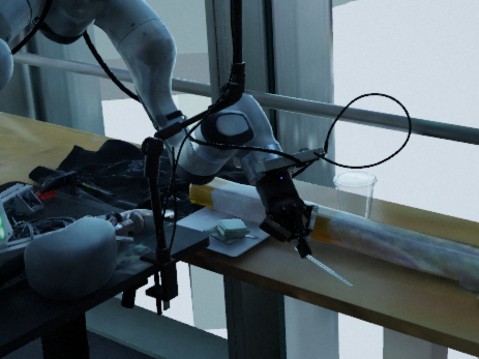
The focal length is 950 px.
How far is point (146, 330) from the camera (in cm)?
316.4
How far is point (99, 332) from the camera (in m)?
3.18
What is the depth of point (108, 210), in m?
1.98
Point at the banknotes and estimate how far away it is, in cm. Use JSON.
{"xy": [219, 237], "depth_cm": 197.9}
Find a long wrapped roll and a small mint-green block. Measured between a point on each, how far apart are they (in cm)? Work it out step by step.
Long wrapped roll: pixel (362, 234), depth ≈ 188.9 cm
Small mint-green block: pixel (239, 227), depth ≈ 199.4 cm
Difference in the image plane ≈ 24.7 cm
Depth difference = 199.4 − 188.9 = 10.5 cm
Straight-line distance = √(difference in the image plane² + depth difference²) = √(24.7² + 10.5²) = 26.8 cm
